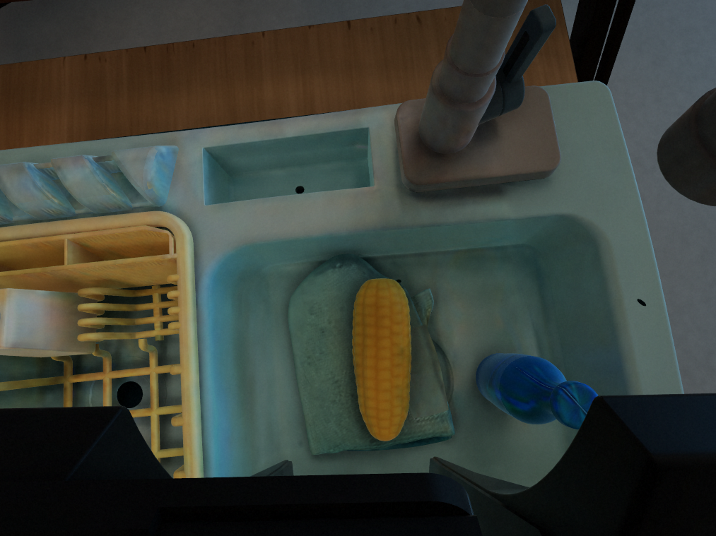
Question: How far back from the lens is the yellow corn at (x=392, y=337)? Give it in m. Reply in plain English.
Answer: From the lens, the yellow corn at (x=392, y=337) is about 0.226 metres away.

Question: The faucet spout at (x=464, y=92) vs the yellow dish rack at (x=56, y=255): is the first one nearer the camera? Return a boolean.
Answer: True

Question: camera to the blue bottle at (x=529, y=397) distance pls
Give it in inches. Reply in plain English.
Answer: Seen from the camera, the blue bottle at (x=529, y=397) lies at a depth of 7.4 inches.

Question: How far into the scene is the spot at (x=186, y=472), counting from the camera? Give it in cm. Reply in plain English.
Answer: The spot at (x=186, y=472) has a depth from the camera of 19.6 centimetres.

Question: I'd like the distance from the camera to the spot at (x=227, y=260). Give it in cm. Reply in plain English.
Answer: Measured from the camera, the spot at (x=227, y=260) is 22.9 centimetres away.

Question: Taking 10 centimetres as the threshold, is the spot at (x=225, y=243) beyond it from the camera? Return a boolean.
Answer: True

